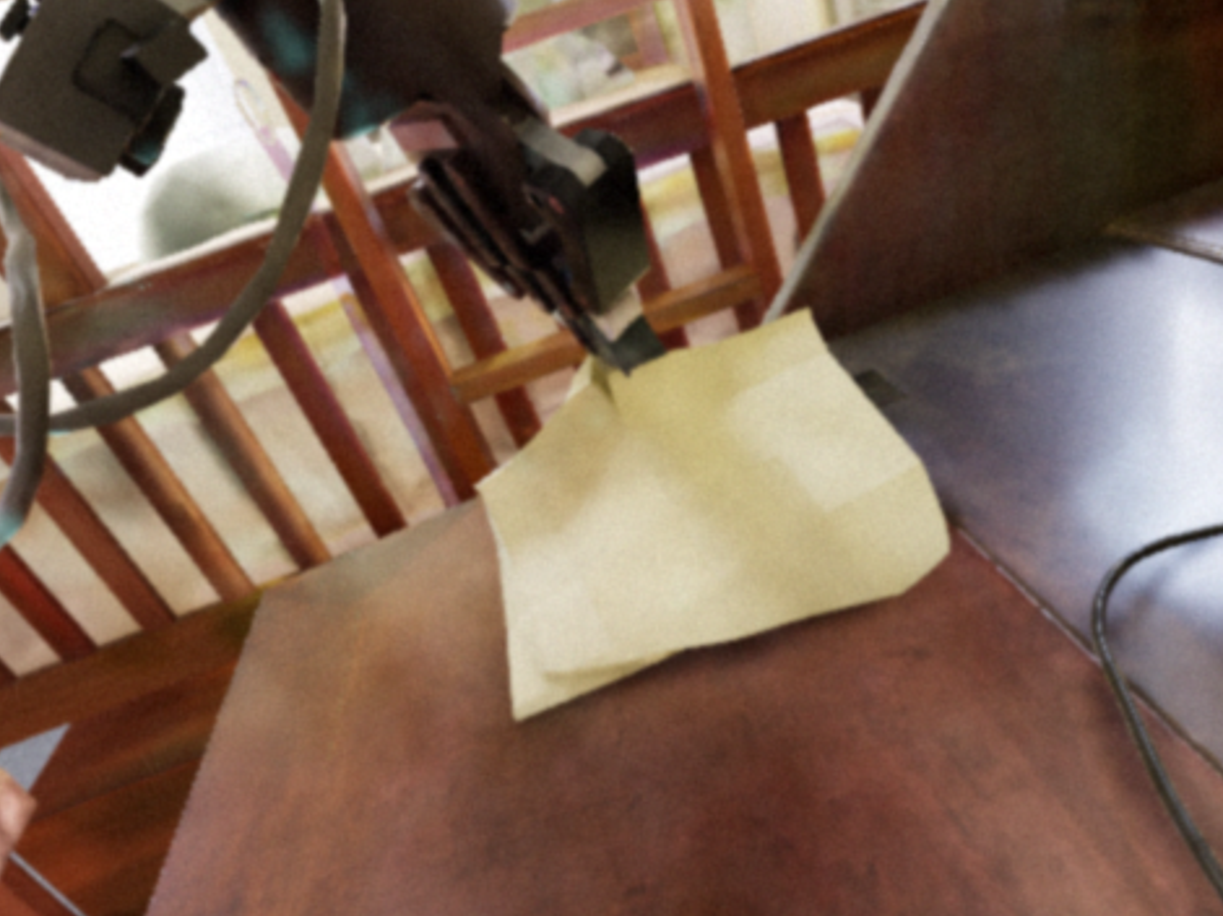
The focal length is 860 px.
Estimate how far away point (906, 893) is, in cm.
22.1
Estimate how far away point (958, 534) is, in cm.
33.1
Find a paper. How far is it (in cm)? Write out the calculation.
Location: (672, 454)
Endpoints: (497, 556), (889, 426)
Size in the image = sqrt((889 - 497)^2 + (556 - 426)^2) = 413 px
Real size ≈ 16.6 cm
Distance = focal length * real size / size in the image = 860 * 16.6 / 413 = 34.6 cm
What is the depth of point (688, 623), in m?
0.316
